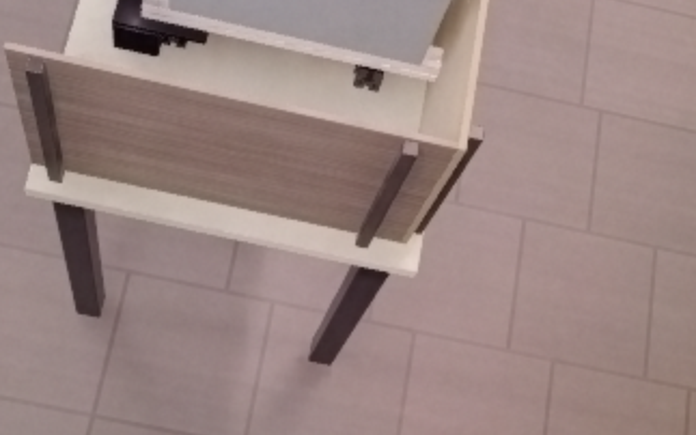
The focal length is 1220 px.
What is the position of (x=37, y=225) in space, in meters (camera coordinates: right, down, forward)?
(-0.644, 0.015, 2.539)

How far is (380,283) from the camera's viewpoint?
1959mm

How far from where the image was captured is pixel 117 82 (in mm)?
1457

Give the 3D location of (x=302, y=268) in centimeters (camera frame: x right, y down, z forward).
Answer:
(-9.6, 10.7, 259.5)

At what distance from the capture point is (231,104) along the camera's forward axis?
1.459 meters

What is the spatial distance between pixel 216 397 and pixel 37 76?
3.866 feet

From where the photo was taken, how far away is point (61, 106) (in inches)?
61.11

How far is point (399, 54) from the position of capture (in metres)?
1.750

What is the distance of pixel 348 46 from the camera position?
1.751 m

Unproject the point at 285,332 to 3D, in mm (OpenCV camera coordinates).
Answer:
(-130, 239, 2544)

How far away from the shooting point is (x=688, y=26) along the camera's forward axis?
2942 millimetres

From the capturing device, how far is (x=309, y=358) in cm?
251.5

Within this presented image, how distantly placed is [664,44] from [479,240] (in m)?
0.703

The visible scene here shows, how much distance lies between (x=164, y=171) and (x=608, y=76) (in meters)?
1.474

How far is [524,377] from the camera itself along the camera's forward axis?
8.498 feet
